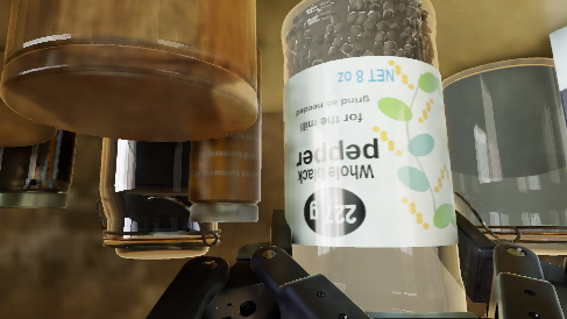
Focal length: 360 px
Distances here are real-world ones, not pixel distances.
point (439, 174) ↔ point (314, 215) distance:
4.6 cm.
point (439, 174) distance from viewpoint:
12.8 cm.
point-to-point distance point (380, 177)–point (167, 262):
29.6 cm.
measured depth of point (22, 29):
11.3 cm.
viewer distance to point (558, 8):
19.3 cm.
point (314, 215) depth:
12.8 cm.
